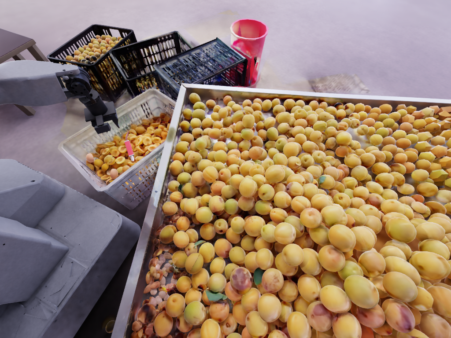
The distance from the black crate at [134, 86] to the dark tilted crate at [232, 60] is 0.579 metres.
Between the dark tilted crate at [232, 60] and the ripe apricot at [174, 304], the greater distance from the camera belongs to the dark tilted crate.
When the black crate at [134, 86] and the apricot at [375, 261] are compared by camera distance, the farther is the black crate.
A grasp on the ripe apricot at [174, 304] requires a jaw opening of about 0.043 metres.
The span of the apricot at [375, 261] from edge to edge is 0.042 metres.
